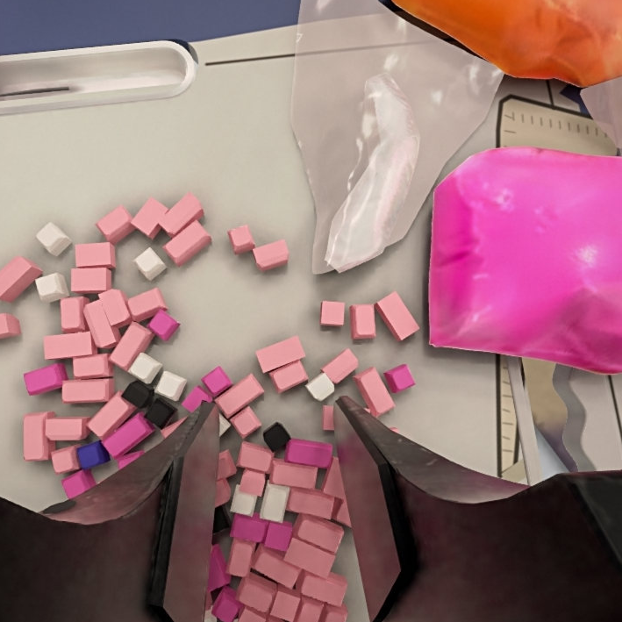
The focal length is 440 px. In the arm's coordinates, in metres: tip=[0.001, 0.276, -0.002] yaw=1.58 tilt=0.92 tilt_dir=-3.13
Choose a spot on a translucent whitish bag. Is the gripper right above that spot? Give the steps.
Translucent whitish bag: pixel (365, 173)
Spot straight below the gripper: (272, 393)
Offset right in the image: about 0.035 m
Offset up in the image: about 0.076 m
Image right, in the arm's axes = (cos(yaw), sin(yaw)) = (cos(1.58), sin(1.58)) = (-0.009, 1.000)
Image up, in the arm's axes = (-sin(yaw), cos(yaw)) = (-1.000, -0.009)
Move = offset right * image right + offset up * image up = 0.035 * (-0.009, 1.000) + 0.076 * (-1.000, -0.009) = (-0.076, 0.034) m
Target = tip + move = (0.001, 0.276) + (-0.076, 0.034) = (-0.075, 0.310) m
Distance to move = sqrt((-0.076)^2 + 0.034^2) = 0.083 m
Lined up (within 0.02 m)? 0.083 >= 0.02, so no
